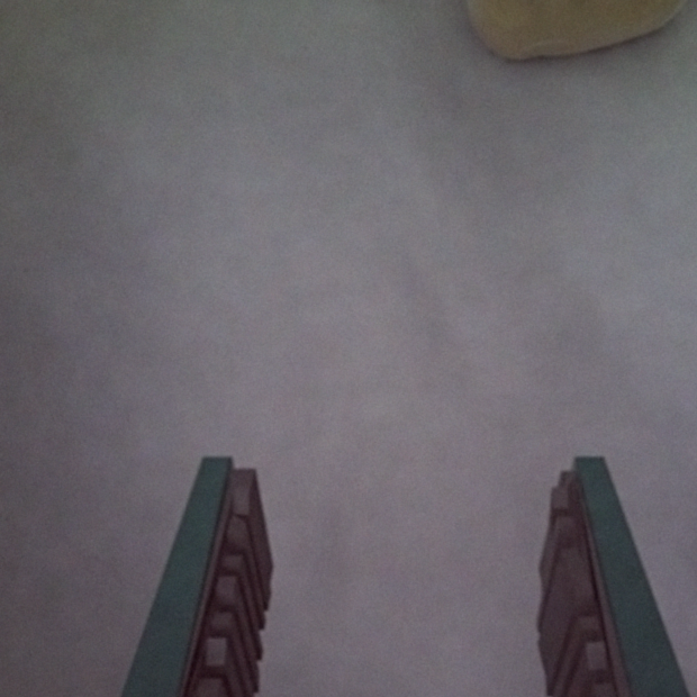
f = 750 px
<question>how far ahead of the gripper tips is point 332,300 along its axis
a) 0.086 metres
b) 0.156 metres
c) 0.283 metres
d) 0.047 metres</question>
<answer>b) 0.156 metres</answer>
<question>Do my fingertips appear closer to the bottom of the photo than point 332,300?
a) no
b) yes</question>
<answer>b) yes</answer>
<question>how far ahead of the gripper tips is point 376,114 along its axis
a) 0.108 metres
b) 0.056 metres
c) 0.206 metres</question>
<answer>c) 0.206 metres</answer>
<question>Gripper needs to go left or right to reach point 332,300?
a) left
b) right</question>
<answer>a) left</answer>
